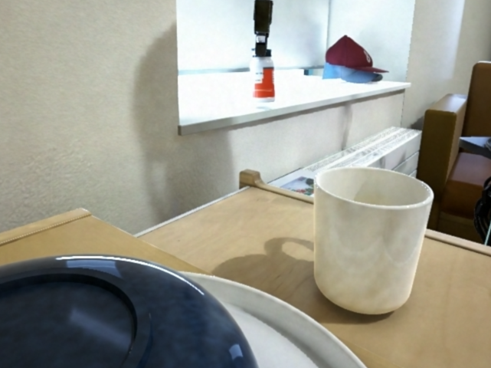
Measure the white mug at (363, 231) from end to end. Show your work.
Physical span ≈ 12.3 cm
Edges: (345, 308), (378, 168)
Apparent span = √((378 - 345)² + (308 - 168)²) = 144 px
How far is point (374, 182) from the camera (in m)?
0.35
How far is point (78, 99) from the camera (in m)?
0.46
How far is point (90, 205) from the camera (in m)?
0.49
